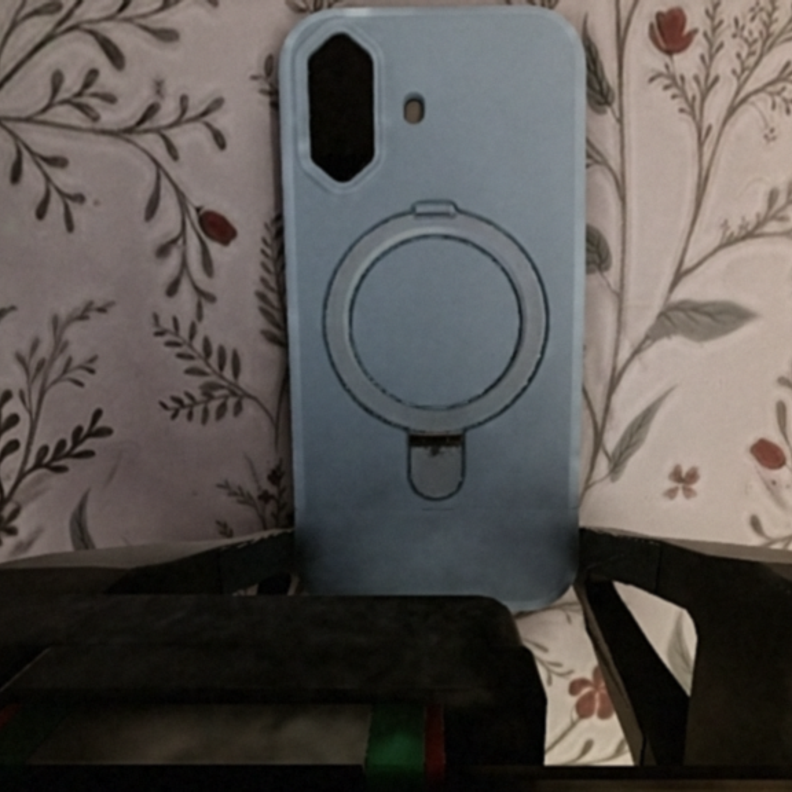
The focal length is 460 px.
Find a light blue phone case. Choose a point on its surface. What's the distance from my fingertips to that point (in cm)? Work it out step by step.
Where the fingertips would meet: pixel (436, 551), depth ≈ 13.1 cm
Light blue phone case: pixel (382, 349), depth ≈ 11.7 cm
Forward = object depth − fingertip depth = 11.7 − 13.1 = -1.4 cm
Right of the fingertips ≈ -1.4 cm
Down from the fingertips ≈ -5.5 cm
Total distance = √(forward² + right² + down²) = √((-1.4)² + (-1.4)² + (-5.5)²) = 5.8 cm
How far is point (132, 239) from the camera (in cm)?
12.9
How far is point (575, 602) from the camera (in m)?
0.14
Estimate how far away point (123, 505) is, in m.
0.14
